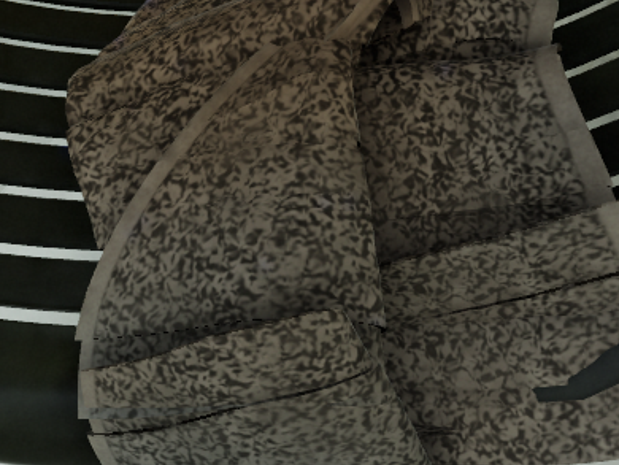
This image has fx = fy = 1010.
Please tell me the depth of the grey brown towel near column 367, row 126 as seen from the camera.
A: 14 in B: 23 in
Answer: A
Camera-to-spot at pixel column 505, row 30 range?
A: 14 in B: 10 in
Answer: A
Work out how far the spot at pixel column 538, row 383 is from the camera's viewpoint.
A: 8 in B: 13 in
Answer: B
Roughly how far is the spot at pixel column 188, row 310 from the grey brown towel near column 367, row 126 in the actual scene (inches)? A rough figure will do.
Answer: 4 in
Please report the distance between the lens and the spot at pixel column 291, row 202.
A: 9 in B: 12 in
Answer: B
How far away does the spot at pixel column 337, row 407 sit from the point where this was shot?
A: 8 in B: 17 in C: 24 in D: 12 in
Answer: D
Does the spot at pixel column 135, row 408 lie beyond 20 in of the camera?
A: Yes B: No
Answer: B
